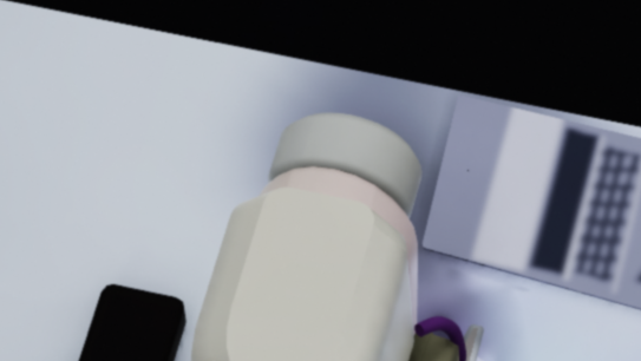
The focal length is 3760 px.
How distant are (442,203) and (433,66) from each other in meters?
0.937

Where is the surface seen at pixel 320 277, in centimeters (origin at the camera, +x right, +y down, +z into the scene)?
(0.0, 5.1, 194.8)

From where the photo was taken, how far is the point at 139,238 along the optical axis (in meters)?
2.260

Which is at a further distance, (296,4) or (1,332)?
(296,4)

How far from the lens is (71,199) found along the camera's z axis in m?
2.275

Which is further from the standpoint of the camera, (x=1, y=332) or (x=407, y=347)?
(x=1, y=332)

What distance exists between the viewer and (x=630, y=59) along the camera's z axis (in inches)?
125.46

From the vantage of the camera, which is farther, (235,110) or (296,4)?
(296,4)

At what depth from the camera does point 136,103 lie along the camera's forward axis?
7.575 ft

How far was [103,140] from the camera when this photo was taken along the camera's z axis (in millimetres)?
2296

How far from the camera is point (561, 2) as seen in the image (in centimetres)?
321.9

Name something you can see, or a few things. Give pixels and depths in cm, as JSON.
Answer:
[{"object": "black rectangular block", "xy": [146, 335], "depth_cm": 219.8}, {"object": "flat rectangular printed sheet", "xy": [490, 209], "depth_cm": 225.7}]

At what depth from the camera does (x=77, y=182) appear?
2282 millimetres

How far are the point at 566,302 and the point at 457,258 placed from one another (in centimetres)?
7.1

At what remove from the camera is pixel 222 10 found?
10.593 ft

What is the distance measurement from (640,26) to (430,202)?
0.972 m

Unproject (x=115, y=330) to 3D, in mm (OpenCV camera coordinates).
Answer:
(-120, 88, 2200)

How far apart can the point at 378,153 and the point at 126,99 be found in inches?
13.50
